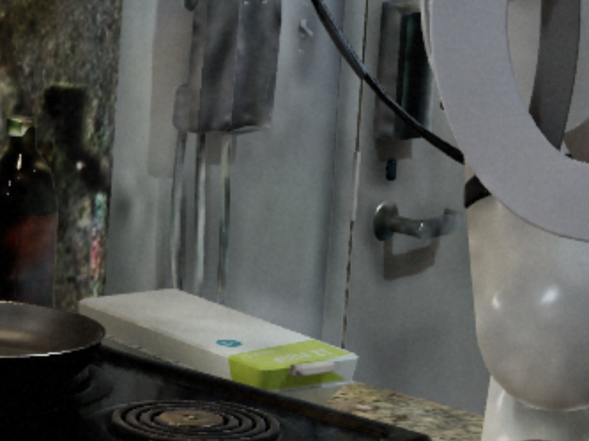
(1) Report the depth value at the stove burner coil @ <214, 420>. (Unit: m) Round it.
Solution: The camera sees the stove burner coil @ <214, 420> at a depth of 2.0 m.
(2) What's the depth of the spot at pixel <91, 201> in this frame (m)? Round it.
Solution: The camera sees the spot at pixel <91, 201> at a depth of 2.6 m.
(3) I'd like to know the distance between the spot at pixel <22, 344> and the stove burner coil @ <214, 420>. (Unit: m) Round it.
Solution: The distance of the spot at pixel <22, 344> from the stove burner coil @ <214, 420> is about 0.3 m.
(4) At what distance from the camera does the spot at pixel <478, 66> appear (m)? Round it.
Solution: In camera coordinates, the spot at pixel <478, 66> has a depth of 0.9 m.
(5) Distance of the spot at pixel <391, 169> from the lens (m)? Round it.
Solution: Judging by eye, the spot at pixel <391, 169> is 3.0 m from the camera.
